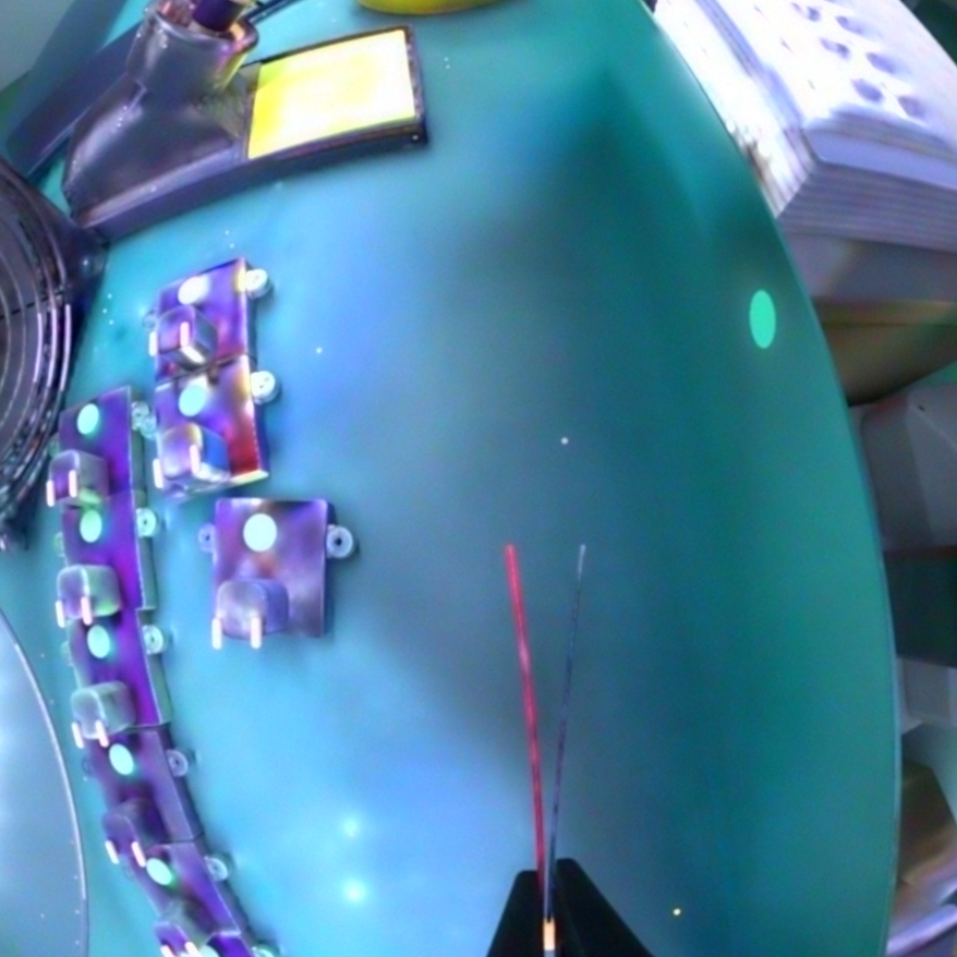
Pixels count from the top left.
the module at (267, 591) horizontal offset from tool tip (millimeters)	left by 65
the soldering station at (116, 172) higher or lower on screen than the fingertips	higher
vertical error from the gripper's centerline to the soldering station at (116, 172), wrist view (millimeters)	up by 183
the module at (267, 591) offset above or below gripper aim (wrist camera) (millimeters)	up by 39
